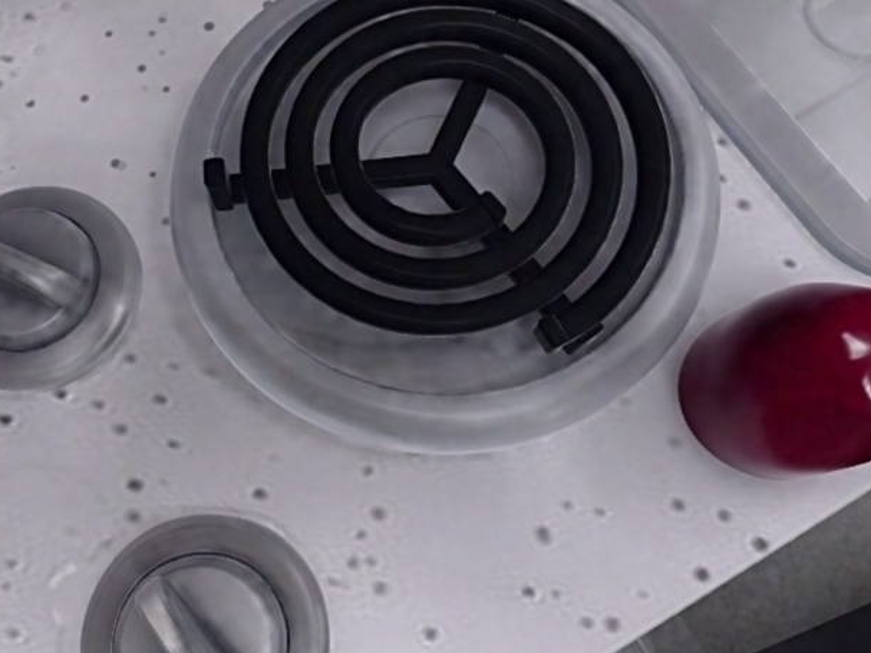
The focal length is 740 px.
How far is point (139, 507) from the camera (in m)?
0.170
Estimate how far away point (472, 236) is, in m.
0.166
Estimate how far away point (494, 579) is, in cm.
16.2
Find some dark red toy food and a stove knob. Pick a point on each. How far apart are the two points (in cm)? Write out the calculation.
Dark red toy food: at (841, 383), depth ≈ 13.2 cm
Stove knob: at (181, 620), depth ≈ 14.4 cm
Offset in the image plane ≈ 12.9 cm
Depth offset = 14.4 − 13.2 = 1.2 cm
Distance = √(offset in the image plane² + depth offset²) = √(12.9² + 1.2²) = 13.0 cm
